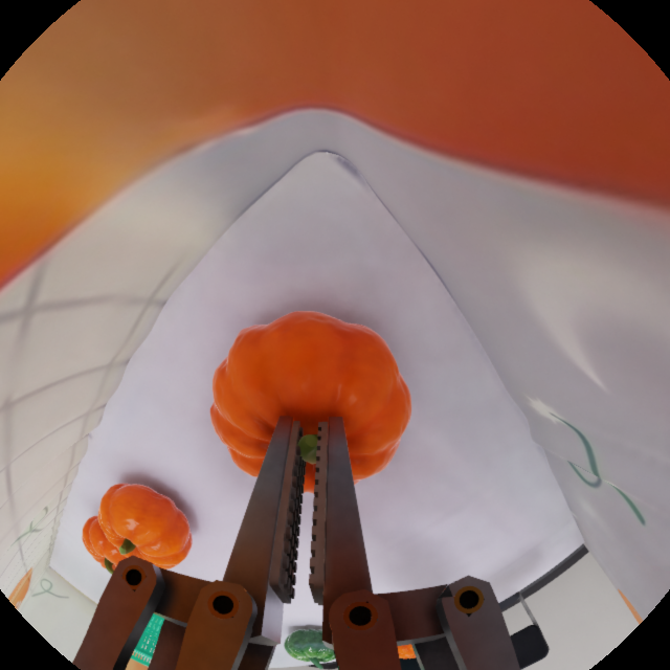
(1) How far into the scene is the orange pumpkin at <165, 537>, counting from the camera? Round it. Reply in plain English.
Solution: Approximately 15 cm.
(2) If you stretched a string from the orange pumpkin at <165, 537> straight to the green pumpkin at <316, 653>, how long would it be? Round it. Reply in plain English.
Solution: Roughly 30 cm.
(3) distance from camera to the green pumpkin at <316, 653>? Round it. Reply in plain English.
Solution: 21 cm or so.
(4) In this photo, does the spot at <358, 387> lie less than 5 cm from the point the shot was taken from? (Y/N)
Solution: N
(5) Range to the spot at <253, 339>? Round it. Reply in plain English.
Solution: Maybe 10 cm.
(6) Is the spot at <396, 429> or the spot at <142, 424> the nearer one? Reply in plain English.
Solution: That would be the spot at <396, 429>.
